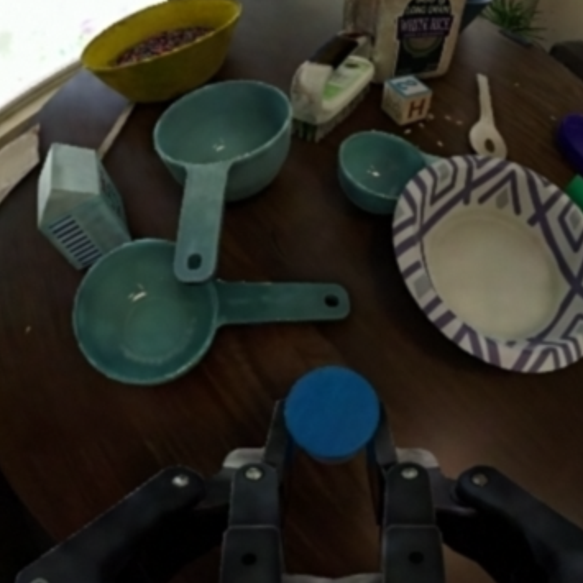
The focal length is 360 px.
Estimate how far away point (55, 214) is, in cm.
17.5
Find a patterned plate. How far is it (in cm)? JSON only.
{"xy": [462, 260], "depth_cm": 22.9}
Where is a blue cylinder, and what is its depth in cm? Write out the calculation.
Position in the image: (339, 417)
Opposite edges: (299, 444), (365, 379)
Size in the image = √((365 − 299)² + (444 − 379)²) = 93 px
Physical size ≈ 2.9 cm
Distance = focal length × physical size / size in the image = 360 × 2.9 / 93 = 11.2 cm
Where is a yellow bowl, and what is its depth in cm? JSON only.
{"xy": [130, 81], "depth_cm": 25.8}
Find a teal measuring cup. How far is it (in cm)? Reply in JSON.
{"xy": [225, 140], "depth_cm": 26.5}
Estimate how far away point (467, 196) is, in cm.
23.7
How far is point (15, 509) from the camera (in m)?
0.683
